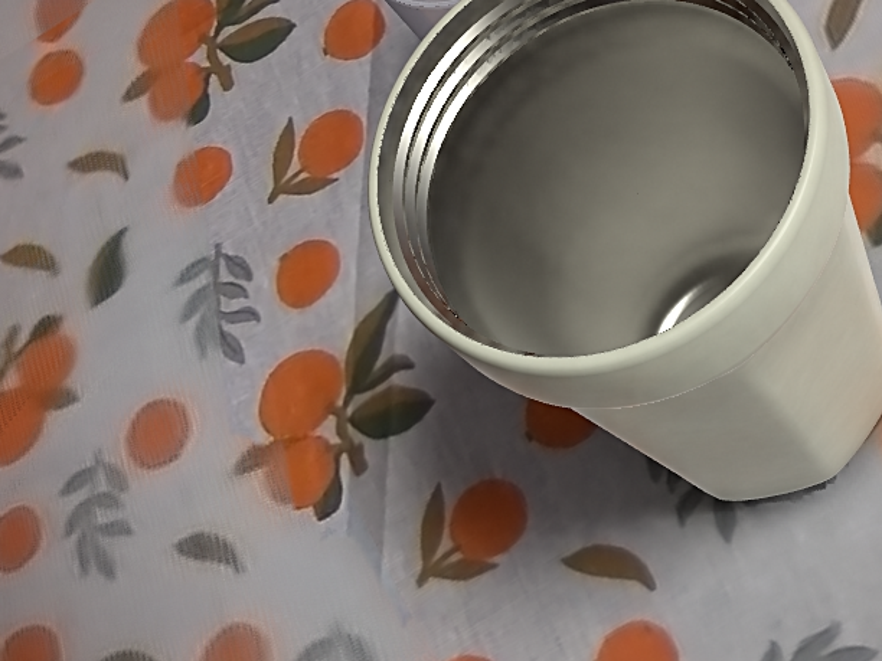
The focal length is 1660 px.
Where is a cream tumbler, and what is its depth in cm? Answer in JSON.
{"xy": [688, 248], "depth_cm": 41.2}
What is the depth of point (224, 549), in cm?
45.9
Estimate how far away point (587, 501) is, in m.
0.424
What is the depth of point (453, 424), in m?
0.446
